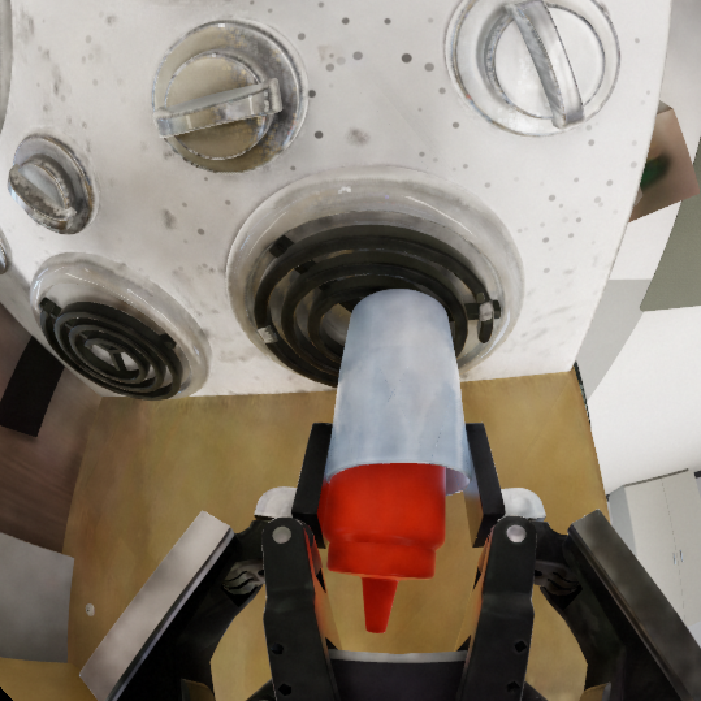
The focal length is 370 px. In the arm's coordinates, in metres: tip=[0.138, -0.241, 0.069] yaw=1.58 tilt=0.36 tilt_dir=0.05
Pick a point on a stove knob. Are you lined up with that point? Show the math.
Stove knob: at (533, 48)
Going straight down, the gripper lands at: (398, 338)
Error right in the image ≈ 0.034 m
Error up in the image ≈ 0.108 m
Image right, in the arm's axes = (cos(yaw), sin(yaw)) = (cos(1.58), sin(1.58)) = (-0.009, 1.000)
Image up, in the arm's axes = (-sin(yaw), cos(yaw)) = (-1.000, -0.009)
Move = error right * image right + error up * image up = 0.034 * (-0.009, 1.000) + 0.108 * (-1.000, -0.009) = (-0.108, 0.033) m
Goal = tip + move = (0.138, -0.241) + (-0.108, 0.033) = (0.030, -0.208) m
Distance to move = sqrt((-0.108)^2 + 0.033^2) = 0.113 m
Lined up (within 0.02 m)? 0.113 >= 0.02, so no
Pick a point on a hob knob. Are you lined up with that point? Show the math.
Hob knob: at (225, 95)
Going straight down, the gripper lands at: (398, 338)
Error right in the image ≈ -0.047 m
Error up in the image ≈ 0.097 m
Image right, in the arm's axes = (cos(yaw), sin(yaw)) = (cos(1.58), sin(1.58)) = (-0.009, 1.000)
Image up, in the arm's axes = (-sin(yaw), cos(yaw)) = (-1.000, -0.009)
Move = error right * image right + error up * image up = -0.047 * (-0.009, 1.000) + 0.097 * (-1.000, -0.009) = (-0.097, -0.048) m
Goal = tip + move = (0.138, -0.241) + (-0.097, -0.048) = (0.041, -0.289) m
Distance to move = sqrt((-0.097)^2 + (-0.048)^2) = 0.108 m
Lined up (within 0.02 m)? 0.108 >= 0.02, so no
